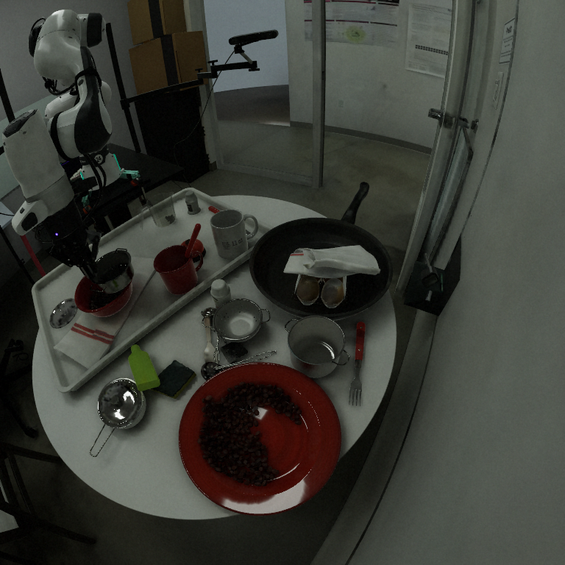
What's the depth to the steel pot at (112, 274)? 545 mm
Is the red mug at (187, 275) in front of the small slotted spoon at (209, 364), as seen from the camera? no
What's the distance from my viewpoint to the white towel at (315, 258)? 521 mm
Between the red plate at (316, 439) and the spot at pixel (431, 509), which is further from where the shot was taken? the red plate at (316, 439)
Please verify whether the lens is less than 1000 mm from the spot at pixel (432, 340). yes
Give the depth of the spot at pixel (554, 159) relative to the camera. 210 mm
